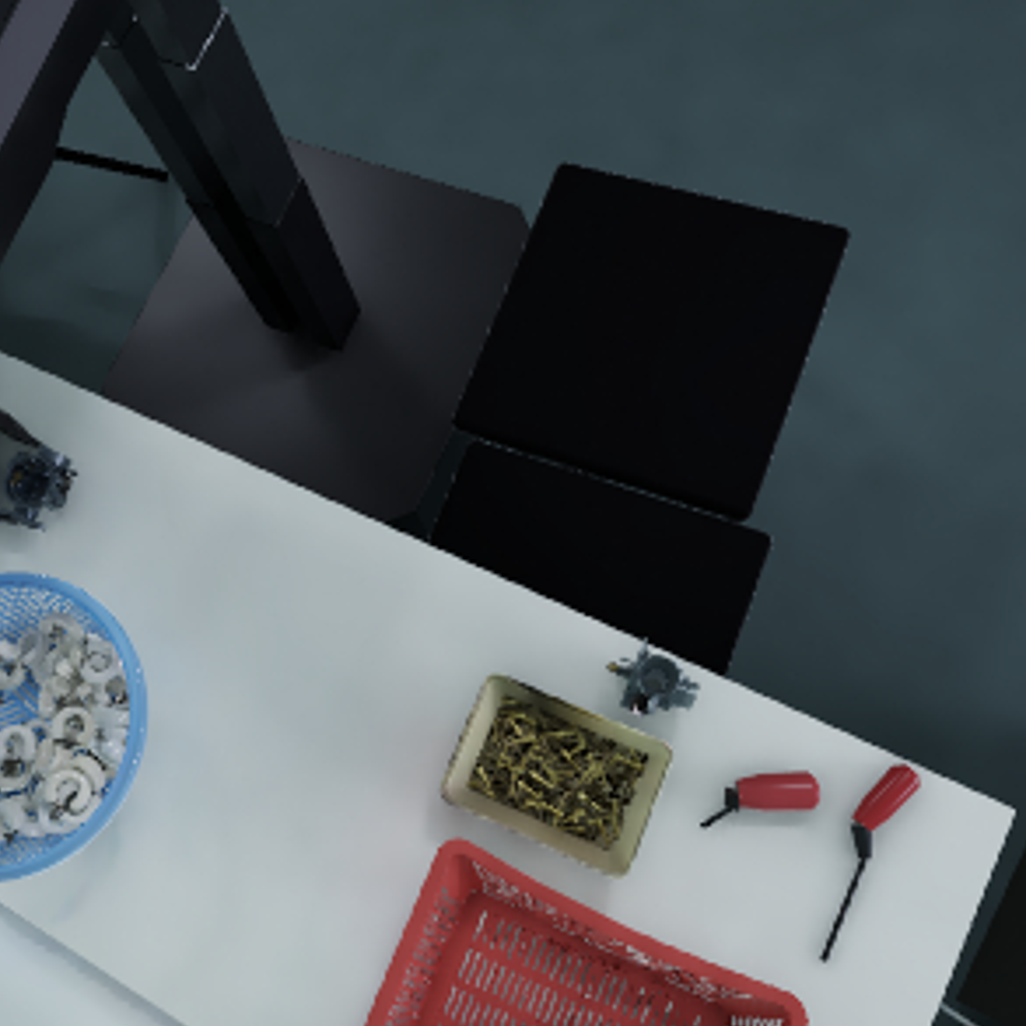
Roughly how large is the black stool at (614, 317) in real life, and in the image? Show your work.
Real span ≈ 41.4 cm
Edges: (507, 281), (797, 378)
Span in the image = sqrt((797 - 507)^2 + (378 - 281)^2) = 306 px
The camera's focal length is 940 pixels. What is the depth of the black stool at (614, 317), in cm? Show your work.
Depth = focal length * real span / span in the image = 940 * 41.4 / 306 = 127.2 cm
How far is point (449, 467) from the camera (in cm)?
154.0
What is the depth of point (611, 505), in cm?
123.6
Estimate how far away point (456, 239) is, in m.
1.55
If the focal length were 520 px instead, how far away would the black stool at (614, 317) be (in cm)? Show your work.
Depth = focal length * real span / span in the image = 520 * 41.4 / 306 = 70.4 cm
